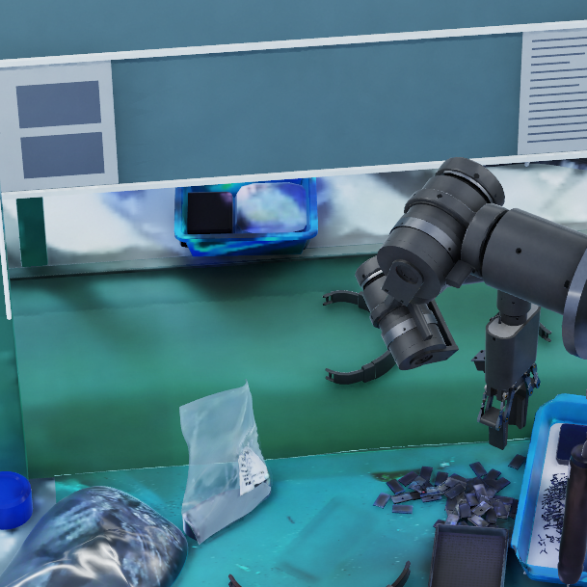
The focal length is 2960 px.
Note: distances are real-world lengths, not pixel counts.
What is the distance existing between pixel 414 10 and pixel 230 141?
0.318 meters

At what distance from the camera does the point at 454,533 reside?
397.8cm

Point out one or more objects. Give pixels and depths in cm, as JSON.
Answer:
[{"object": "blue tray", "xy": [546, 424], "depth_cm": 414.2}, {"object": "dark grey tray", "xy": [458, 565], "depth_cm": 393.2}]

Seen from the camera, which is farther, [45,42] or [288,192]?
[288,192]

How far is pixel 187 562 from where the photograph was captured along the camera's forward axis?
13.016 ft

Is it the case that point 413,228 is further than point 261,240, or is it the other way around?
point 261,240

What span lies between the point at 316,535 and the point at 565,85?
70.1cm

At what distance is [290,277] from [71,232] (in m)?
0.352

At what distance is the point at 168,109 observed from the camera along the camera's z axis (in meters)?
3.993

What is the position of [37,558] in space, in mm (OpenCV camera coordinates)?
(-340, 351, 3921)

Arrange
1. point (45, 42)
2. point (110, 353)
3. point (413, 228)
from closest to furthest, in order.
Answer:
point (413, 228) → point (45, 42) → point (110, 353)

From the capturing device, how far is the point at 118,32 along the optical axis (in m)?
3.905

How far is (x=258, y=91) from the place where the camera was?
398.9 cm

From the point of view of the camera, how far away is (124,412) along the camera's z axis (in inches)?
165.47

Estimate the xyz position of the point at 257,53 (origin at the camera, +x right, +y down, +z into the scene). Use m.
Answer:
(-0.048, -0.321, 3.949)

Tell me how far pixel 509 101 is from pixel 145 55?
0.509 meters

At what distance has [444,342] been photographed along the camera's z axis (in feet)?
11.926

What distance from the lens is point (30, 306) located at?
14.393ft
